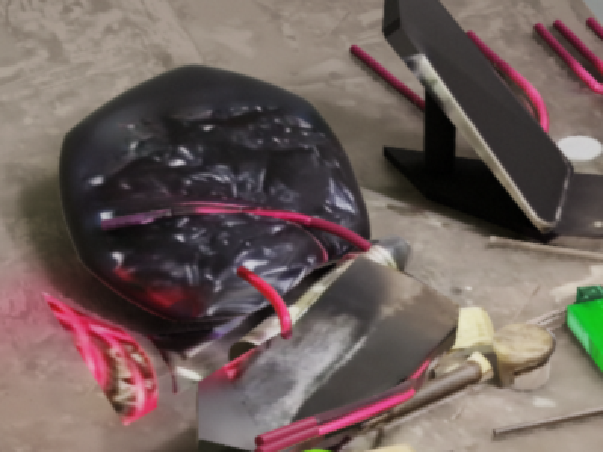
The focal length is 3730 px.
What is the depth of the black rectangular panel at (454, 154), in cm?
205.7
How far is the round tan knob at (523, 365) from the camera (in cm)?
192.2
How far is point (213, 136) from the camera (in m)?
2.028
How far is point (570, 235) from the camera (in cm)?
201.0
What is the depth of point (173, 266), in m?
1.932
